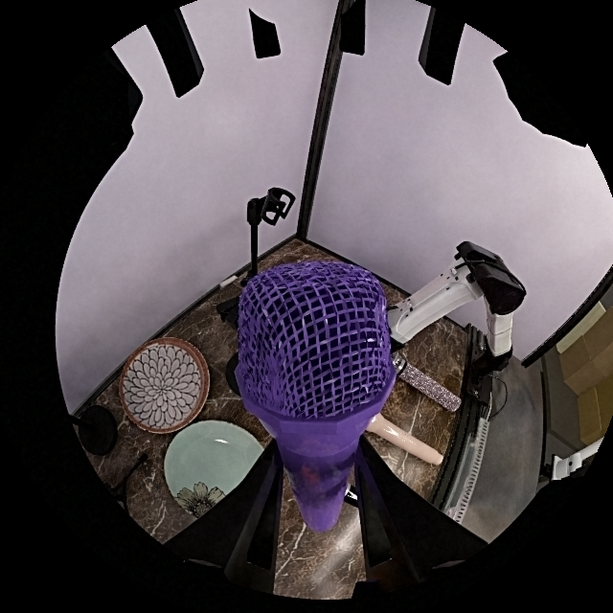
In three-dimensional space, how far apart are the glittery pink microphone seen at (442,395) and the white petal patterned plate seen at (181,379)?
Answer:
about 23 inches
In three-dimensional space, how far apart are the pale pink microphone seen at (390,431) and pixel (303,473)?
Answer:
about 15 inches
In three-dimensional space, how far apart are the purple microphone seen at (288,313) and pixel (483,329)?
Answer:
about 34 inches
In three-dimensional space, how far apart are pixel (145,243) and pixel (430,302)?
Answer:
about 21 inches
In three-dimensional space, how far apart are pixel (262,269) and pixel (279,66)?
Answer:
about 23 inches
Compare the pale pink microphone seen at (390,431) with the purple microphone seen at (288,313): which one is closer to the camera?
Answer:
the purple microphone
